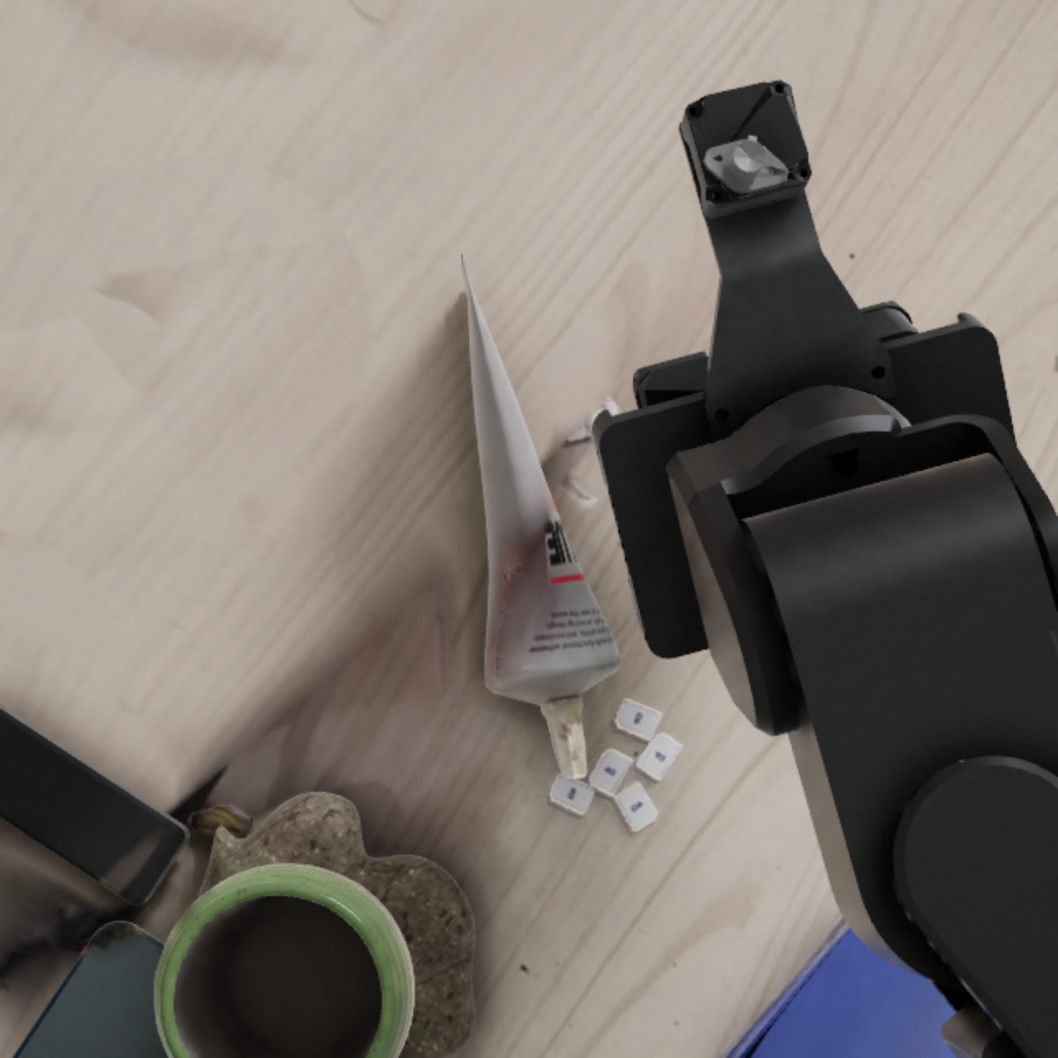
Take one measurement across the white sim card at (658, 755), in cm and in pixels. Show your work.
Physical size ≈ 1.3 cm
Endpoints: (646, 773), (672, 737)
Apparent size = √((672 - 646)² + (773 - 737)²) = 44 px
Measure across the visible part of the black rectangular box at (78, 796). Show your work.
Physical size ≈ 2.7 cm
Endpoints: (45, 847), (97, 768)
Apparent size = √((97 - 45)² + (847 - 768)²) = 95 px
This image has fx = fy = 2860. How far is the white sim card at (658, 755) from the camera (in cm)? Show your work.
Depth = focal length · physical size / apparent size = 2860 · 1.3 / 44 = 84.5 cm
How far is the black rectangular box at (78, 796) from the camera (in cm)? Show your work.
Depth = focal length · physical size / apparent size = 2860 · 2.7 / 95 = 81.3 cm
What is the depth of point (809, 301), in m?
0.694
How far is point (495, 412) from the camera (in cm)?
79.4
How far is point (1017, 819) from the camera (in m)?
0.595
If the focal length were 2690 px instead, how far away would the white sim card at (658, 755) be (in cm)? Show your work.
Depth = focal length · physical size / apparent size = 2690 · 1.3 / 44 = 79.5 cm
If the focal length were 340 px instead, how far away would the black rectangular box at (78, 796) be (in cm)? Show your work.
Depth = focal length · physical size / apparent size = 340 · 2.7 / 95 = 9.7 cm
